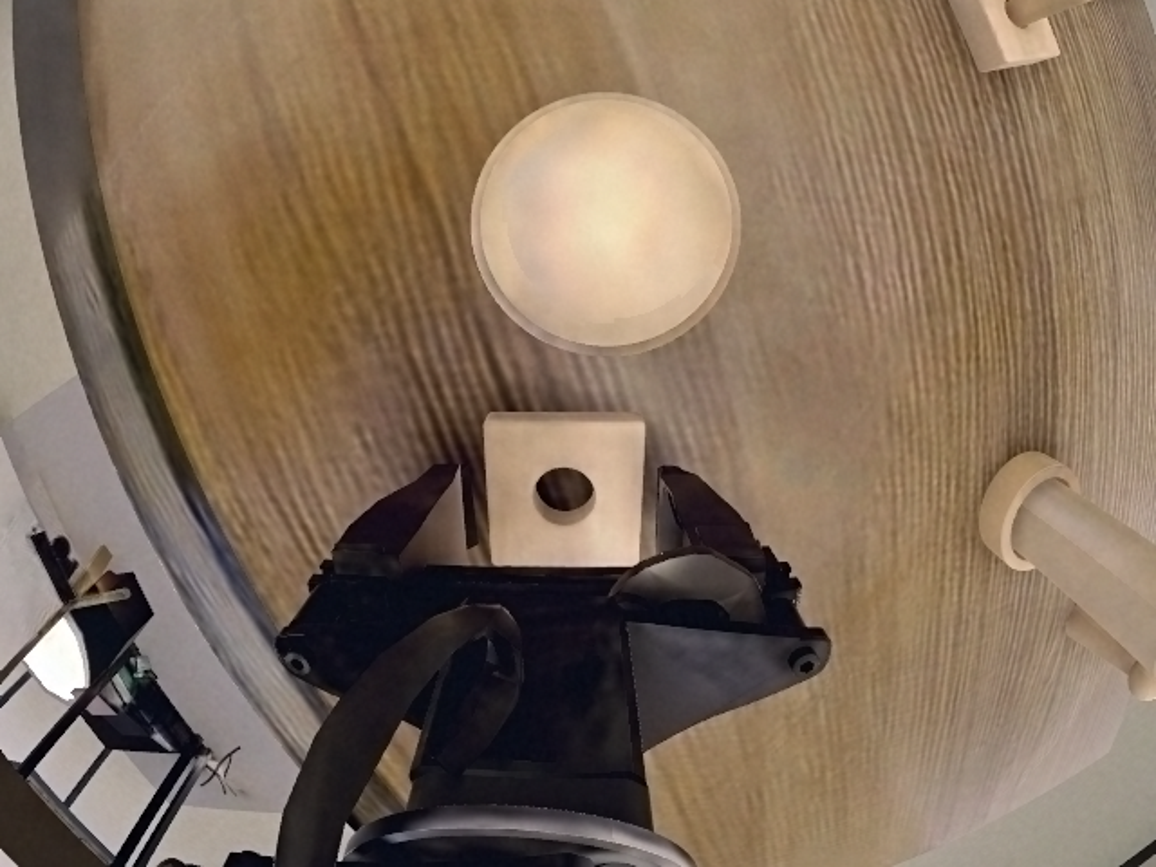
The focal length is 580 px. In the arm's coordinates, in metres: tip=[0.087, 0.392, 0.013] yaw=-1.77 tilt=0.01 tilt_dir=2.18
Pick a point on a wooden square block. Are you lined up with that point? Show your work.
Wooden square block: pixel (584, 537)
Going straight down, the gripper lands at: (562, 488)
Error right in the picture: about 0.007 m
Error up in the picture: about -0.011 m
Picture right, in the arm's axes = (cos(yaw), sin(yaw)) = (cos(-1.77), sin(-1.77)) = (-0.198, -0.980)
Picture up, in the arm's axes = (-sin(yaw), cos(yaw)) = (0.980, -0.198)
Move = error right * picture right + error up * picture up = 0.007 * (-0.198, -0.980) + (-0.011) * (0.980, -0.198) = (-0.012, -0.005) m
Target = tip + move = (0.087, 0.392) + (-0.012, -0.005) = (0.075, 0.387) m
Length of the move = sqrt((-0.012)^2 + (-0.005)^2) = 0.013 m
Lined up (within 0.02 m)? 0.013 < 0.02, so yes
